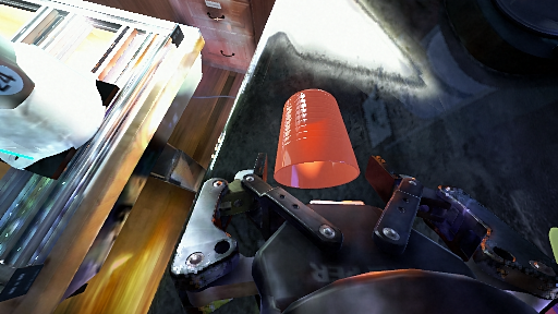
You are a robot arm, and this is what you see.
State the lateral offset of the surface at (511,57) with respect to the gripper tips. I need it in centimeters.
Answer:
Estimate: 26.8cm to the right.
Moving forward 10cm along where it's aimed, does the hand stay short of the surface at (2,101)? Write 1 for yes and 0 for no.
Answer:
0
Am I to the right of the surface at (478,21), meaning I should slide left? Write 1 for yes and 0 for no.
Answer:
0
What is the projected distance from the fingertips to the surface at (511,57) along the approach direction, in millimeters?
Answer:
Approximately 118mm.
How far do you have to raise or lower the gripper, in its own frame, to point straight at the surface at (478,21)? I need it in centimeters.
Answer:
The gripper should go 13.8cm up.
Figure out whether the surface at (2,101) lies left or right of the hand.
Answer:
From what I can see, left.
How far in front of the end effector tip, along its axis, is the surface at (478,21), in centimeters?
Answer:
About 15.7cm.
